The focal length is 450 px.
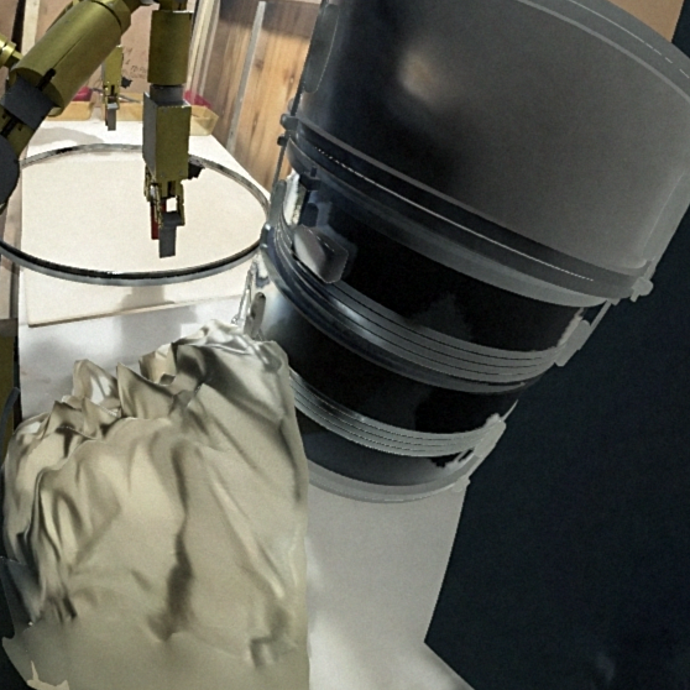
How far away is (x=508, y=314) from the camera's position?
319 millimetres

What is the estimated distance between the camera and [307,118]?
0.318 meters

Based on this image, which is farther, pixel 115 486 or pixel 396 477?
pixel 396 477

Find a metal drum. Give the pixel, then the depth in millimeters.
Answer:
(581, 177), 229 millimeters

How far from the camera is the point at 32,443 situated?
347mm

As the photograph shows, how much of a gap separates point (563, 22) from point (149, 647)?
1.552 ft

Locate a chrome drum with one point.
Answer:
(380, 413)

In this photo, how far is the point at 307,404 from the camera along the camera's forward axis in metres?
0.410

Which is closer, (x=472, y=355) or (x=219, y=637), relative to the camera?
(x=219, y=637)

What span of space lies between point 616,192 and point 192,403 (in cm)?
34.9

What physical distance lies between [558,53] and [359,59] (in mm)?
130

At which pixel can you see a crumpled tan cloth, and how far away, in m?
(127, 584), 0.272 m

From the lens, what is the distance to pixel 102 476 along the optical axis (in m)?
0.309

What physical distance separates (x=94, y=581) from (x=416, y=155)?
0.374 meters

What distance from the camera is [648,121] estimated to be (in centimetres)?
20.4

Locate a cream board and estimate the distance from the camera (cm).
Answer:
(67, 301), 52.0 cm

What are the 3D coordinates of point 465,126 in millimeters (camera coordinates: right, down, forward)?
(73, -123, 231)

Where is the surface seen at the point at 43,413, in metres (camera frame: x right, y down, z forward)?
(-0.310, 0.080, 0.390)

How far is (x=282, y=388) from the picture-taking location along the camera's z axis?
0.373 metres

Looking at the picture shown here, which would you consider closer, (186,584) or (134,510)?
(186,584)

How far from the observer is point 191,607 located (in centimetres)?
27.3
